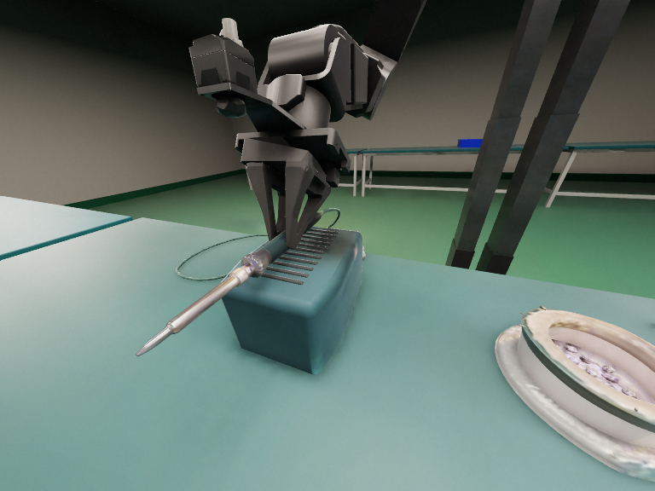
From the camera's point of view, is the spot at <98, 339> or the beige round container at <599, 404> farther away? the spot at <98, 339>
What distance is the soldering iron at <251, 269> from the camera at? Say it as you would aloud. sixteen centimetres
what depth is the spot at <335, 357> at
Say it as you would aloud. twenty-one centimetres
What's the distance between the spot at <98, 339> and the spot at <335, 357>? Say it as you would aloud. twenty-nine centimetres
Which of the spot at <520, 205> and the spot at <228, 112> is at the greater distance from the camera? the spot at <520, 205>
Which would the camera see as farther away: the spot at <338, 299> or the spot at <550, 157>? the spot at <550, 157>
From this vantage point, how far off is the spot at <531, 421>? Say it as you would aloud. sixteen centimetres
